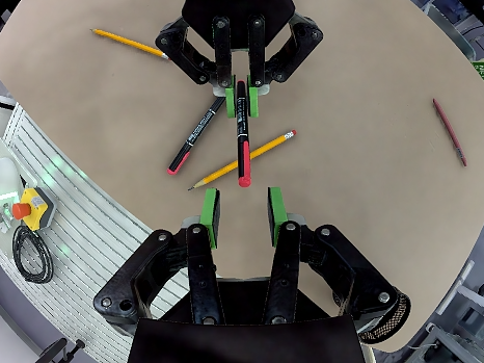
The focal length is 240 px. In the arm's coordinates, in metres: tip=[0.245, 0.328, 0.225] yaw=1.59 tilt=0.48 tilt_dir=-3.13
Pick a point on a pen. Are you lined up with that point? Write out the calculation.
Pen: pixel (460, 151)
Where the gripper would land: (244, 181)
Error right in the picture ≈ 0.391 m
Error up in the picture ≈ 0.032 m
Picture right, in the arm's axes = (cos(yaw), sin(yaw)) = (cos(1.59), sin(1.59)) = (-0.019, 1.000)
Picture up, in the arm's axes = (-sin(yaw), cos(yaw)) = (-1.000, -0.019)
Move = error right · picture right + error up · picture up = 0.391 · (-0.019, 1.000) + 0.032 · (-1.000, -0.019) = (-0.039, 0.390) m
Goal = tip + move = (0.245, 0.328) + (-0.039, 0.390) = (0.206, 0.718) m
Distance to move = √((-0.039)² + 0.390²) = 0.392 m
Lined up (within 0.02 m)? 0.392 ≥ 0.02, so no
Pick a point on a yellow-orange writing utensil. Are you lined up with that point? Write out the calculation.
Yellow-orange writing utensil: pixel (144, 48)
Where the gripper would land: (244, 181)
Error right in the picture ≈ -0.139 m
Error up in the picture ≈ 0.200 m
Picture right, in the arm's axes = (cos(yaw), sin(yaw)) = (cos(1.59), sin(1.59)) = (-0.019, 1.000)
Picture up, in the arm's axes = (-sin(yaw), cos(yaw)) = (-1.000, -0.019)
Move = error right · picture right + error up · picture up = -0.139 · (-0.019, 1.000) + 0.200 · (-1.000, -0.019) = (-0.197, -0.143) m
Goal = tip + move = (0.245, 0.328) + (-0.197, -0.143) = (0.048, 0.185) m
Distance to move = √((-0.197)² + (-0.143)²) = 0.243 m
Lined up (within 0.02 m)? 0.243 ≥ 0.02, so no
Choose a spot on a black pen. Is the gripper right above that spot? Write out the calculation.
Black pen: pixel (192, 138)
Where the gripper would land: (244, 181)
Error right in the picture ≈ -0.064 m
Error up in the picture ≈ 0.058 m
Picture right, in the arm's axes = (cos(yaw), sin(yaw)) = (cos(1.59), sin(1.59)) = (-0.019, 1.000)
Picture up, in the arm's axes = (-sin(yaw), cos(yaw)) = (-1.000, -0.019)
Move = error right · picture right + error up · picture up = -0.064 · (-0.019, 1.000) + 0.058 · (-1.000, -0.019) = (-0.057, -0.065) m
Goal = tip + move = (0.245, 0.328) + (-0.057, -0.065) = (0.188, 0.263) m
Distance to move = √((-0.057)² + (-0.065)²) = 0.086 m
Lined up (within 0.02 m)? 0.086 ≥ 0.02, so no
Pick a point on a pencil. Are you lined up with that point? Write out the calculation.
Pencil: pixel (272, 143)
Where the gripper would land: (244, 181)
Error right in the picture ≈ 0.039 m
Error up in the picture ≈ 0.048 m
Picture right, in the arm's axes = (cos(yaw), sin(yaw)) = (cos(1.59), sin(1.59)) = (-0.019, 1.000)
Picture up, in the arm's axes = (-sin(yaw), cos(yaw)) = (-1.000, -0.019)
Move = error right · picture right + error up · picture up = 0.039 · (-0.019, 1.000) + 0.048 · (-1.000, -0.019) = (-0.049, 0.038) m
Goal = tip + move = (0.245, 0.328) + (-0.049, 0.038) = (0.196, 0.366) m
Distance to move = √((-0.049)² + 0.038²) = 0.062 m
Lined up (within 0.02 m)? 0.062 ≥ 0.02, so no
